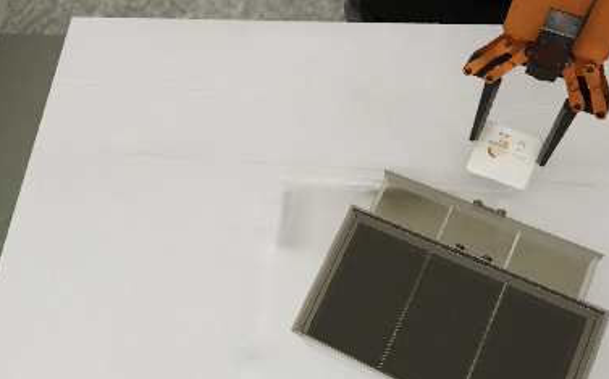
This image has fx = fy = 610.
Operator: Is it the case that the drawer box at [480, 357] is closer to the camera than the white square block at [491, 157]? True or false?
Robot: True.
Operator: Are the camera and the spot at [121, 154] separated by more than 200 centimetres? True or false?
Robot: False.
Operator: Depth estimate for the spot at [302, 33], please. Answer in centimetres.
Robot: 75.3 centimetres.
